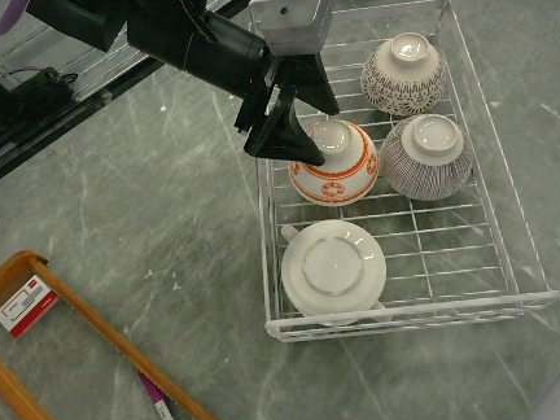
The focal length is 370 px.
Depth check: is the white wire dish rack at (x=542, y=297) in front of the striped bowl at (x=432, y=148) from the camera's point of view?
A) No
B) Yes
B
Could you estimate how far the spot at pixel (x=65, y=83) is from the camera?
A) 0.427 m
B) 0.638 m
B
camera to the spot at pixel (x=406, y=410) distance pls
A) 0.242 m
B) 0.390 m
C) 0.630 m
D) 0.150 m
B
Of the two, the spot at pixel (x=420, y=397) and the spot at pixel (x=139, y=167), which one is farther back?
A) the spot at pixel (x=420, y=397)
B) the spot at pixel (x=139, y=167)
B
camera to the spot at pixel (x=279, y=402) longer than camera to the spot at pixel (x=410, y=22)?
A) No
B) Yes
A
